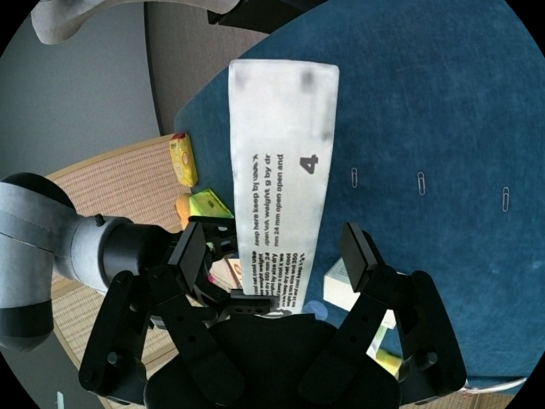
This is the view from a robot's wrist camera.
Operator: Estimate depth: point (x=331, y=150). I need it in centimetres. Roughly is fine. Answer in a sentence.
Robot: The estimated depth of point (x=331, y=150) from the camera is 10 cm.
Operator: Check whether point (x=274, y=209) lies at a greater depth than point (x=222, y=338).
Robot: yes
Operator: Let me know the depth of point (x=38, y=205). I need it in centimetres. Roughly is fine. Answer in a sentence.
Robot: In camera coordinates, point (x=38, y=205) has a depth of 11 cm.
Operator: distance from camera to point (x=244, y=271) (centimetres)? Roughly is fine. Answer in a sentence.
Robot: The camera sees point (x=244, y=271) at a depth of 14 cm.
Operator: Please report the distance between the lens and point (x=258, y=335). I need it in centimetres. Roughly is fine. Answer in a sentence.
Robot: In camera coordinates, point (x=258, y=335) has a depth of 6 cm.
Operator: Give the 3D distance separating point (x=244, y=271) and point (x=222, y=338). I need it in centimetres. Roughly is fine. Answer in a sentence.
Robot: Measured point to point, point (x=244, y=271) and point (x=222, y=338) are 8 cm apart.
